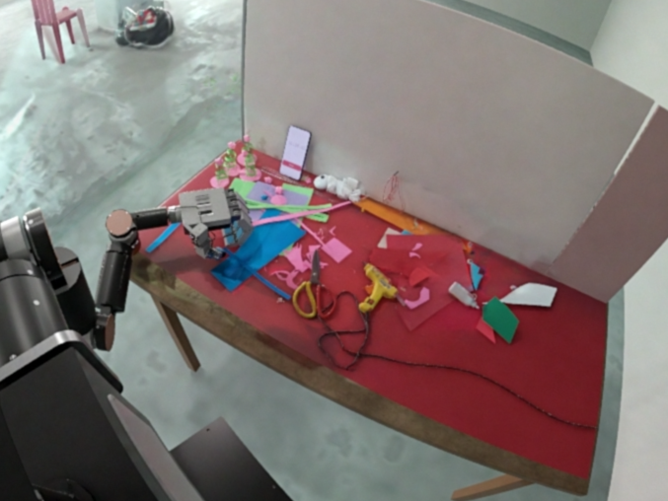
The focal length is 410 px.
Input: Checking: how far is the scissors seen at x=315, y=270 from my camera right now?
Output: About 1010 mm
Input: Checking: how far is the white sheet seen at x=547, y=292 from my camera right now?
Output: About 1026 mm
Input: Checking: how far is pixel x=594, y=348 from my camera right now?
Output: About 936 mm
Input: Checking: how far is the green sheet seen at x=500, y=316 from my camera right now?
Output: About 943 mm
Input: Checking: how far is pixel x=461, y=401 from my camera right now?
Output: About 834 mm
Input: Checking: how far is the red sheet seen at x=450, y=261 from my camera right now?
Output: About 1075 mm
